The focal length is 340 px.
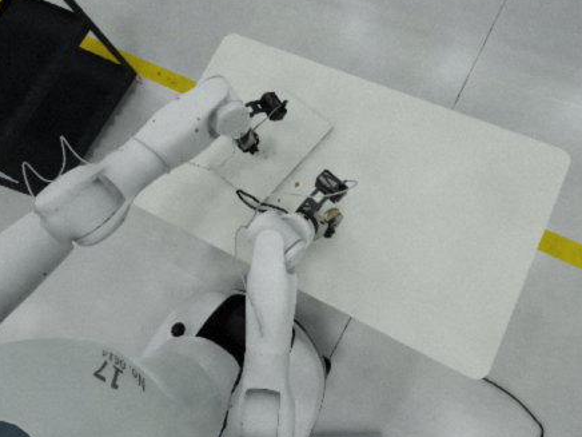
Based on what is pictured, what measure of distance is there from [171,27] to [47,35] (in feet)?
2.087

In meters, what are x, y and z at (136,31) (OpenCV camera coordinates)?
(-0.882, -1.066, 1.881)

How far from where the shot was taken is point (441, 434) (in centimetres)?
126.9

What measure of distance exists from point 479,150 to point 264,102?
0.547 m

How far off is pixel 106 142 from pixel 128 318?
919 mm

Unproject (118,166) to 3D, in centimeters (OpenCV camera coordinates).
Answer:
(-29.4, -8.8, 55.8)

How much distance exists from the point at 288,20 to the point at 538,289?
1.667m

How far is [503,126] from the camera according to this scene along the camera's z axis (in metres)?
1.502

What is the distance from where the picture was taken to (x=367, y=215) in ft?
2.840

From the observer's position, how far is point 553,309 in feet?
4.334

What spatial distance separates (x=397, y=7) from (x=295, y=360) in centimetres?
169.8

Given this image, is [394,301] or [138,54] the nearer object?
[394,301]

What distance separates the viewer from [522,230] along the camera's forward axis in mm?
815

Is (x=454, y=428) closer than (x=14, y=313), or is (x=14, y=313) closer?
(x=454, y=428)

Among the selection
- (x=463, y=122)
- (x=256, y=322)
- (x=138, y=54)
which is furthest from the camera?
(x=138, y=54)

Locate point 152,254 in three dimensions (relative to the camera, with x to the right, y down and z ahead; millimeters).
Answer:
(-653, 169, 1562)

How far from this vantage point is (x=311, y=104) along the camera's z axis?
0.956 m

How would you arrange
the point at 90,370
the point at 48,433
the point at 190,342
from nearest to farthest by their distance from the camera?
the point at 48,433 < the point at 90,370 < the point at 190,342

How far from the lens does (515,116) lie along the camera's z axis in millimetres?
1505

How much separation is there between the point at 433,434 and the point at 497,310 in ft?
2.506

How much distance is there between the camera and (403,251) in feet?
2.740

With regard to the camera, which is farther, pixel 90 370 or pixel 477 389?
pixel 477 389

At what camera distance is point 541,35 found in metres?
1.577
